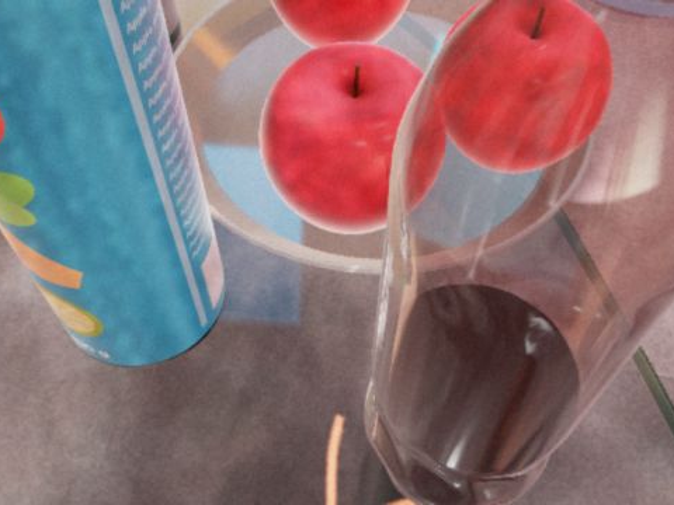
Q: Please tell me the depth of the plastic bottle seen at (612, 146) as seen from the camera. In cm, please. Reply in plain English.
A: About 10 cm from the camera.
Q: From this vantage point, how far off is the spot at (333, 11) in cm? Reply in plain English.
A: Looks like 33 cm.
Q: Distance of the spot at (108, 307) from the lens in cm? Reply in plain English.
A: It's about 24 cm away.
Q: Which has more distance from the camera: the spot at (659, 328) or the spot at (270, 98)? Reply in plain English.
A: That's the spot at (659, 328).
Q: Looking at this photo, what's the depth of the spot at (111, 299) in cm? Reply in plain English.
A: It's roughly 24 cm from the lens.
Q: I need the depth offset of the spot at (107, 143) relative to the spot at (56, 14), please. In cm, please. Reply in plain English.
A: About 3 cm.
